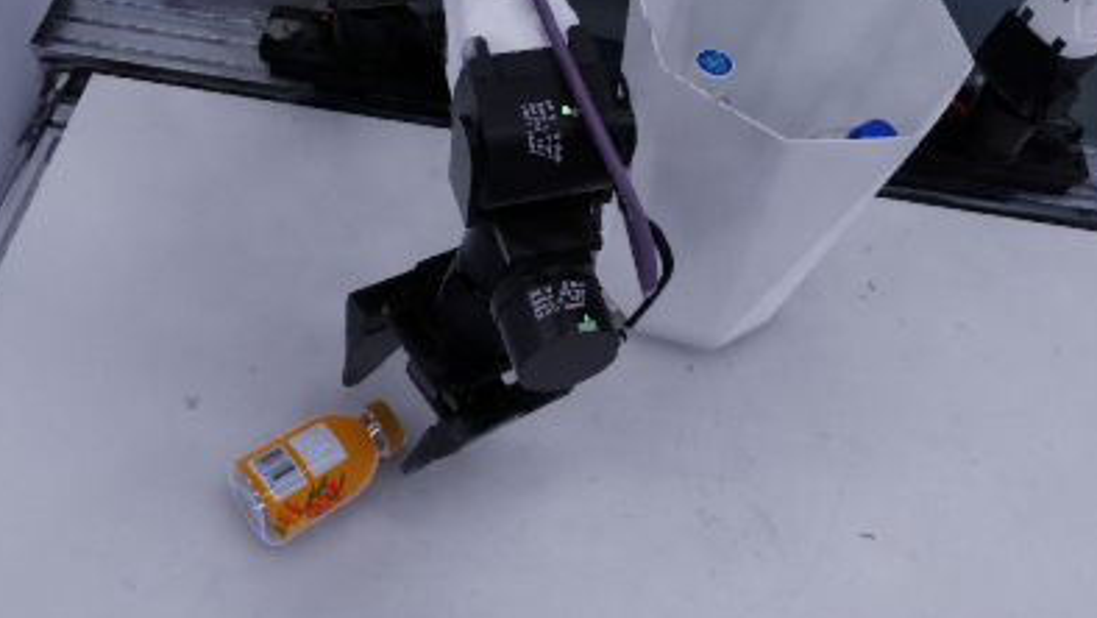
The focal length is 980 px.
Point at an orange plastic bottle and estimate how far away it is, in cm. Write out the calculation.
Location: (343, 460)
Edges: (242, 511), (386, 424)
Apparent size = √((386 - 242)² + (511 - 424)²) = 168 px
Real size ≈ 11.8 cm
Depth = focal length · real size / apparent size = 980 · 11.8 / 168 = 68.8 cm
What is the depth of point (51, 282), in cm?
78.8
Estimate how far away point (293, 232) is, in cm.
84.3
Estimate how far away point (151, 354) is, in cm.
76.4
